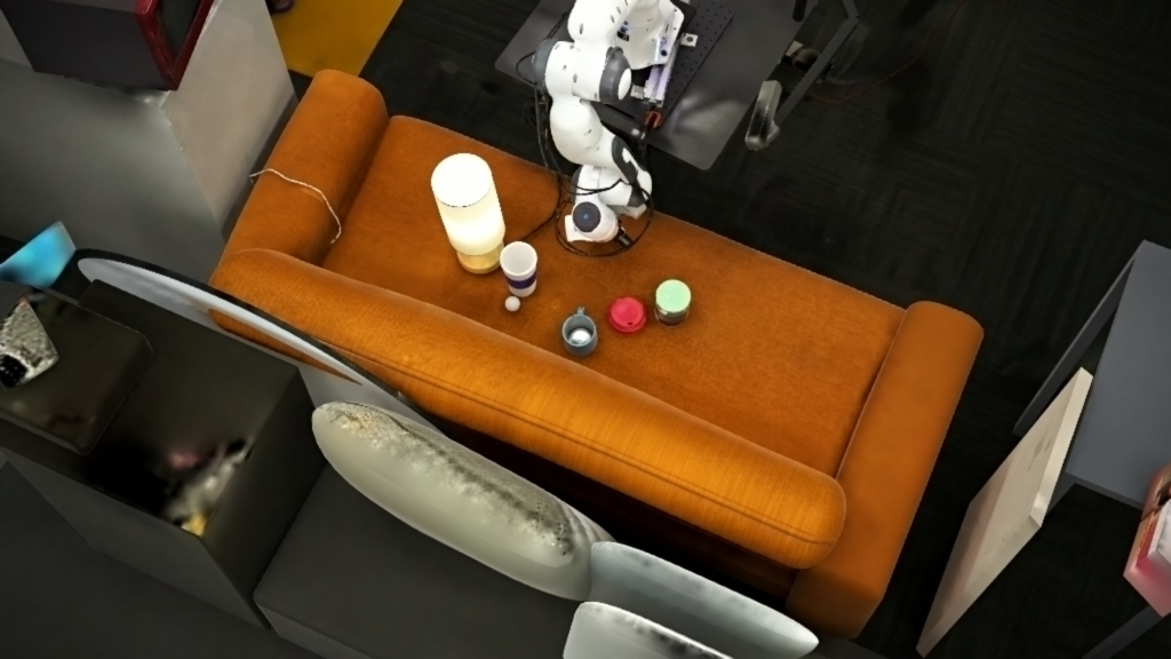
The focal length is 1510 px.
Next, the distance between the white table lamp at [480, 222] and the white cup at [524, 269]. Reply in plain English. Looks like 0.9 ft.
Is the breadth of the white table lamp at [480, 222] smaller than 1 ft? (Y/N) Y
